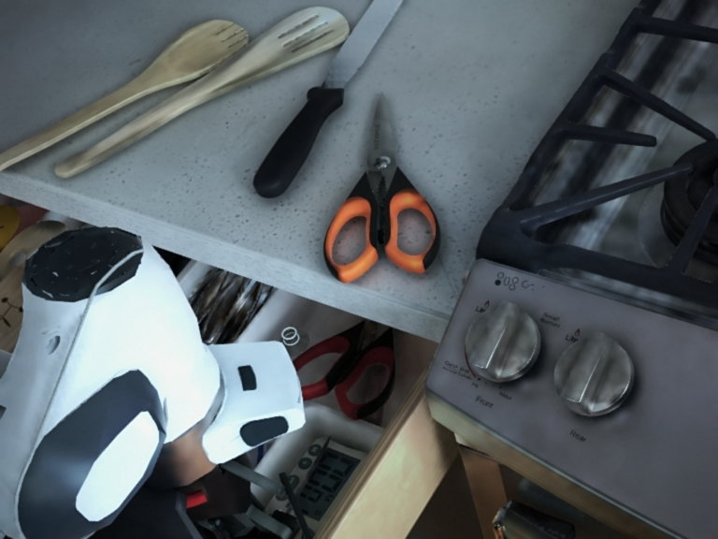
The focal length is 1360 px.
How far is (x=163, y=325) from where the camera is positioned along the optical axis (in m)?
0.78

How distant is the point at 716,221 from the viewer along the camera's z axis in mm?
1008

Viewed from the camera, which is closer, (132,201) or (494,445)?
(494,445)

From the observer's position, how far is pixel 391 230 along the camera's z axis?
1048mm

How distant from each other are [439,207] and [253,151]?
187 millimetres

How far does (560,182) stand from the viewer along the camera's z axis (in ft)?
3.47

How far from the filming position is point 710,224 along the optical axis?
992mm

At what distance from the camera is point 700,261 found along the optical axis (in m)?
1.00

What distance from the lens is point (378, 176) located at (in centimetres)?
110.5

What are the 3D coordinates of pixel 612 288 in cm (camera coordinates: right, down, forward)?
(18.9, 1.4, 101.5)

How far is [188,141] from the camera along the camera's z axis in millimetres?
1193

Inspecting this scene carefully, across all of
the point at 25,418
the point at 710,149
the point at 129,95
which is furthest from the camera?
the point at 129,95

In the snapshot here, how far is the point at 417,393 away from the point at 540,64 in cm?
31.6

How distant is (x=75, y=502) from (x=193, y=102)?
1.807 feet

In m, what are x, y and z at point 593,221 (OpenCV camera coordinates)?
(0.184, -0.038, 1.067)

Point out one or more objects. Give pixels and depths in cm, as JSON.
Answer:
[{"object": "light wooden utensil", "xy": [190, 59], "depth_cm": 126.5}, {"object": "orange handled scissors", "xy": [380, 158], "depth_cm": 111.1}, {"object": "black handled knife", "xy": [307, 123], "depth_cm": 114.9}, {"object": "range knob", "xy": [586, 376], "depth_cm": 88.0}, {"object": "red handled scissors", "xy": [376, 352], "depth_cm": 113.6}]

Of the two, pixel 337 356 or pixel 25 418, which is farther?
pixel 337 356

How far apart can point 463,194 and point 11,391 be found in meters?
0.45
